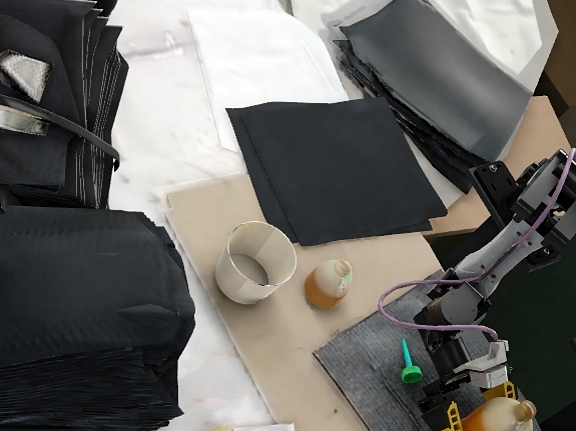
Prompt: Report the depth value at the small cream cup at <239, 276>.
1: 6 ft 2: 11 ft 3: 20 ft
Response: 1

Prompt: What's the depth of the white sheet at <243, 62> in this frame?
1: 14 ft 2: 7 ft
Response: 2

Prompt: Of the two, the black fabric panel at <330, 170> and point <450, 29>, which one is farther back?
1: point <450, 29> 2: the black fabric panel at <330, 170>
Response: 1

Prompt: How far from the camera would you say point <575, 85> is?
1: 9 ft 2: 3 ft 3: 5 ft 4: 16 ft
Response: 1

Prompt: For this image, determine the depth of point <510, 145>.
1: 8 ft 2: 4 ft 3: 17 ft
Response: 1

Prompt: Depth check: is point <509, 421> in front of point <467, 149> from the camera's point of view?
1: No 2: Yes
Response: 2

